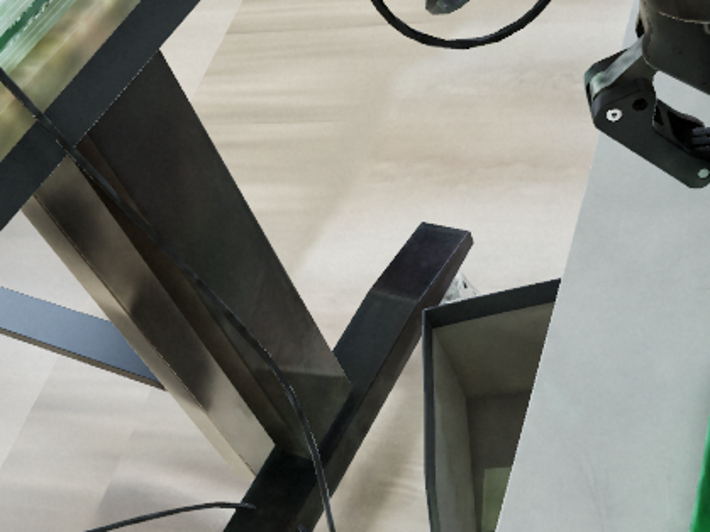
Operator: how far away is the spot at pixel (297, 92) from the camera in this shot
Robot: Estimated at 1.79 m.
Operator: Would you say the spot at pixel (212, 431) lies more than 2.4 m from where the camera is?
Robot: no
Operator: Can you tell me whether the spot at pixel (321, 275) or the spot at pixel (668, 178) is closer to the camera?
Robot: The spot at pixel (668, 178).
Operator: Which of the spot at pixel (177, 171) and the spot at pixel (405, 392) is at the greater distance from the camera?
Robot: That's the spot at pixel (405, 392).
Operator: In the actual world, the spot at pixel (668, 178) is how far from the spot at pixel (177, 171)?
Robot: It comes to 0.42 m.
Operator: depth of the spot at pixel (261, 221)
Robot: I'd say 1.62 m.
